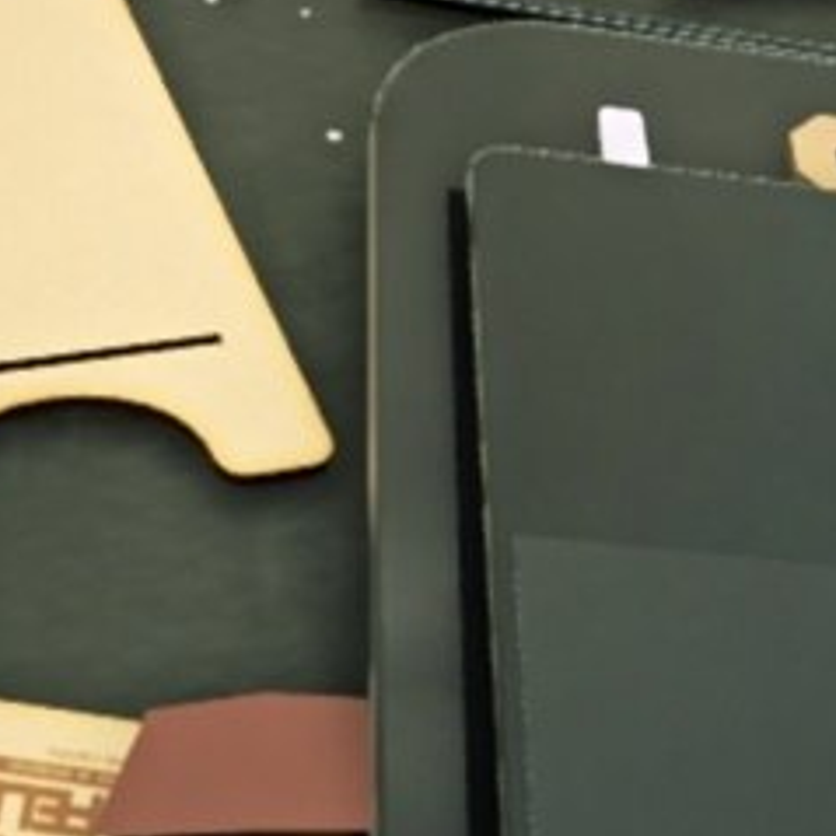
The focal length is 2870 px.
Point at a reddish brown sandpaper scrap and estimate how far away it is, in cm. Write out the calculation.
Location: (267, 830)
Edge pixels: (116, 781), (352, 830)
Span in pixels = √((352 − 116)² + (830 − 781)²) = 241 px
Actual span ≈ 3.3 cm
Distance = focal length × actual span ÷ span in pixels = 2870 × 3.3 ÷ 241 = 39.3 cm
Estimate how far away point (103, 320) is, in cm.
47.7
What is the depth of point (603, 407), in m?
0.452
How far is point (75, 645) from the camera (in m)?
0.428
